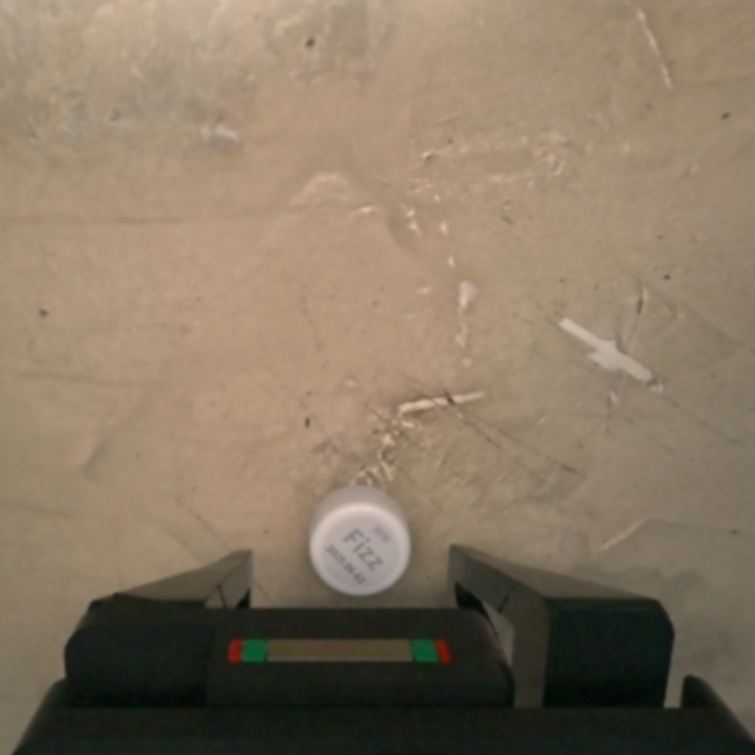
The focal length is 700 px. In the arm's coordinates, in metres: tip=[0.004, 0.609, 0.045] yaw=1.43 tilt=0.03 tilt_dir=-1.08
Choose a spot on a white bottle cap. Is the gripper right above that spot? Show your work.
White bottle cap: pixel (362, 537)
Spot straight below the gripper: (351, 564)
Error right in the image ≈ 0.004 m
Error up in the image ≈ 0.009 m
Image right, in the arm's axes = (cos(yaw), sin(yaw)) = (cos(1.43), sin(1.43)) = (0.140, 0.990)
Image up, in the arm's axes = (-sin(yaw), cos(yaw)) = (-0.990, 0.140)
Move = error right × image right + error up × image up = 0.004 × (0.140, 0.990) + 0.009 × (-0.990, 0.140) = (-0.008, 0.005) m
Target = tip + move = (0.004, 0.609) + (-0.008, 0.005) = (-0.004, 0.614) m
Length of the move = √((-0.008)² + 0.005²) = 0.009 m
Lined up (within 0.02 m)? 0.009 < 0.02, so yes
